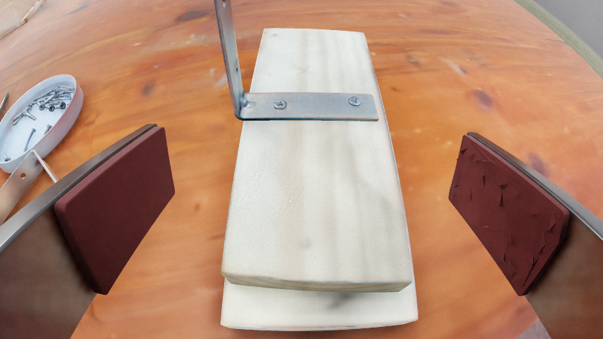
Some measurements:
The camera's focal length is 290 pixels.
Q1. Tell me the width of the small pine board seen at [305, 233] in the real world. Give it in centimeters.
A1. 6.3

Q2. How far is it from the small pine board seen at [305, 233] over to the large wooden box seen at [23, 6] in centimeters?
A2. 70.8

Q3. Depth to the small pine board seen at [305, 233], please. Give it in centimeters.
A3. 9.5

